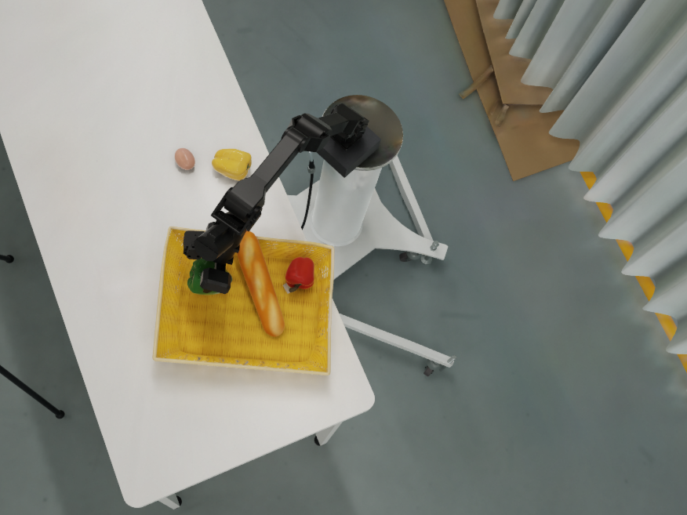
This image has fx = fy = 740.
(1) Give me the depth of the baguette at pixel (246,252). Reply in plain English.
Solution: Around 1.78 meters.
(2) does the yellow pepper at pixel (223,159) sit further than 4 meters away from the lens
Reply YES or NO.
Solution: NO
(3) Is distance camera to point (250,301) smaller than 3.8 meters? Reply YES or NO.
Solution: YES
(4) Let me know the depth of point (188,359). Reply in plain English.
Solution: Roughly 1.70 meters from the viewpoint.
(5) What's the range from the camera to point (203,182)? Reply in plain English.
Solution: 1.93 meters from the camera.
